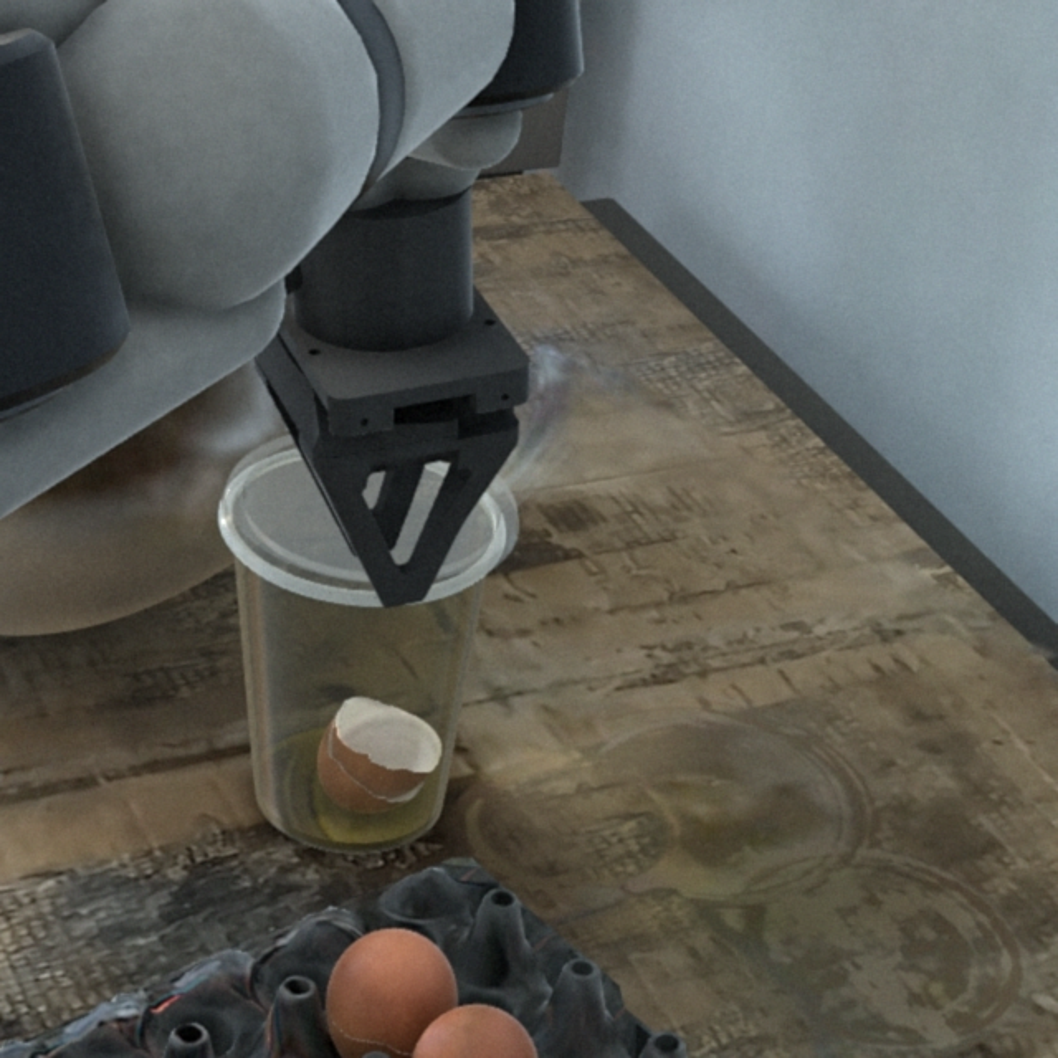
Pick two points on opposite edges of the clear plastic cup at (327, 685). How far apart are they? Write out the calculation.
Real size: about 8.5 cm
Edge pixels: (244, 670), (461, 711)
Size in pixels = sqrt((461 - 244)^2 + (711 - 670)^2) = 221 px
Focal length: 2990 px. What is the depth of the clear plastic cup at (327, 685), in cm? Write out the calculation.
Depth = focal length * real size / size in pixels = 2990 * 8.5 / 221 = 115.0 cm
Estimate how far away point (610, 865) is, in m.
1.190
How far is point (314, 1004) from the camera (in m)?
1.012
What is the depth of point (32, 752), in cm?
121.2
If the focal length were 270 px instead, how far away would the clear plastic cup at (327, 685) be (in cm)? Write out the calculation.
Depth = focal length * real size / size in pixels = 270 * 8.5 / 221 = 10.4 cm
